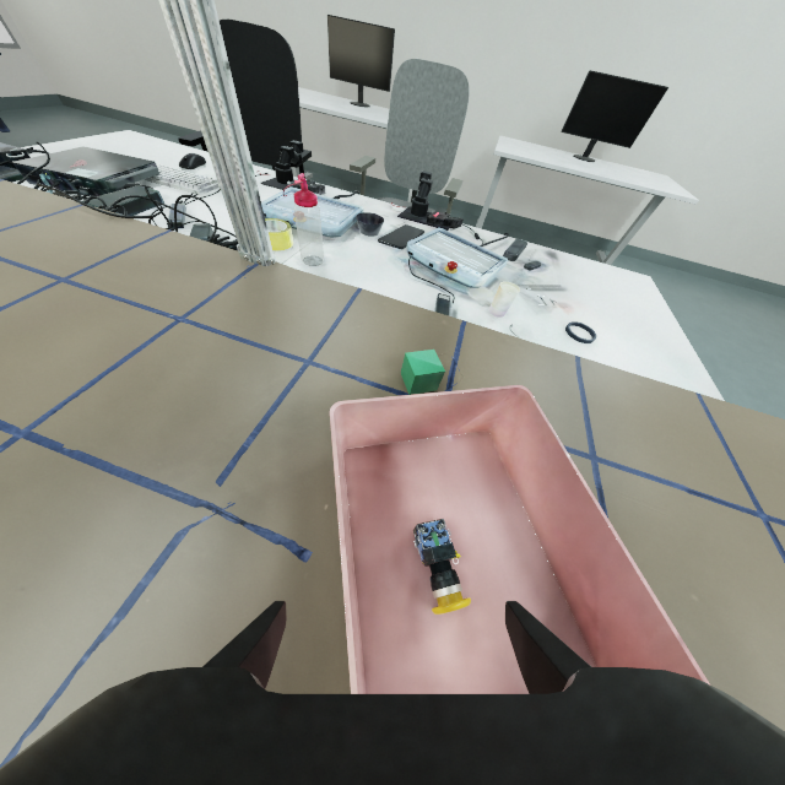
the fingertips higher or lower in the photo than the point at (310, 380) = Lower.
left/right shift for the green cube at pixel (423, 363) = Right 0.05 meters.
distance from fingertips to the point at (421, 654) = 0.21 meters.
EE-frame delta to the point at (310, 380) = Left 0.13 meters; up 0.09 meters; forward 0.32 meters.
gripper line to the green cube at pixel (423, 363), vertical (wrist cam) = Up 0.11 meters.
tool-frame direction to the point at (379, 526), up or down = Down.
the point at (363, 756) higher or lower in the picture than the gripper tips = Lower.
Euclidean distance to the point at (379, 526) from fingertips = 0.21 meters.
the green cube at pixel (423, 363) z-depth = 0.40 meters.
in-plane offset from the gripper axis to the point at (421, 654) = Right 0.03 meters; down 0.16 meters.
